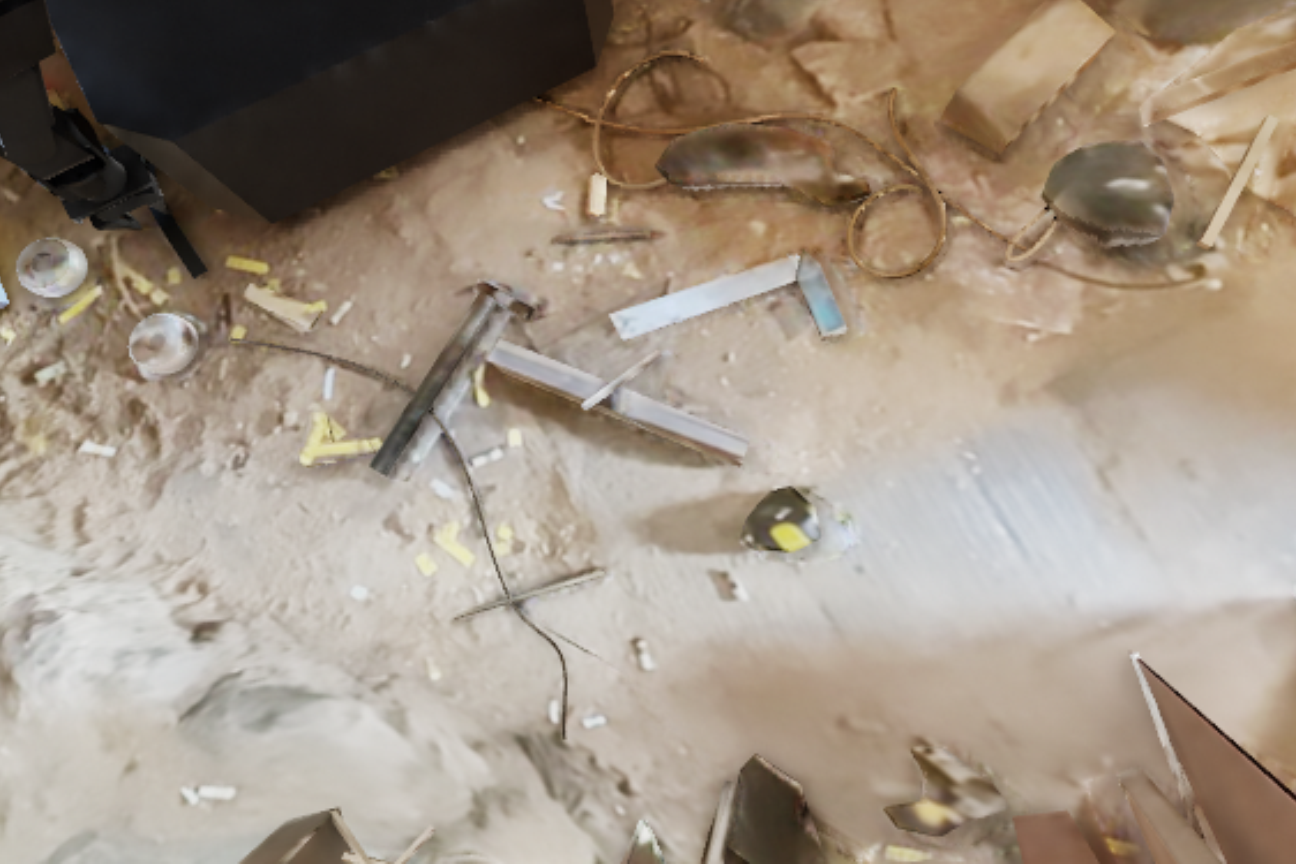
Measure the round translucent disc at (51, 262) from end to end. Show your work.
Actual size: about 7.9 cm
Opposite edges: (51, 237), (51, 296)
Apparent size = 296 - 237 = 59 px
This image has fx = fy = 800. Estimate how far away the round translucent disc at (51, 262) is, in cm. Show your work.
Distance from the camera = focal length * actual size / apparent size = 800 * 7.9 / 59 = 107.1 cm
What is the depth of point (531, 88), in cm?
108.6
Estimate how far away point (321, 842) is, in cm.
71.7
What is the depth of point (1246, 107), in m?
1.130
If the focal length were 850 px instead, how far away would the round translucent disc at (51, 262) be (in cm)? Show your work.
Distance from the camera = focal length * actual size / apparent size = 850 * 7.9 / 59 = 113.8 cm
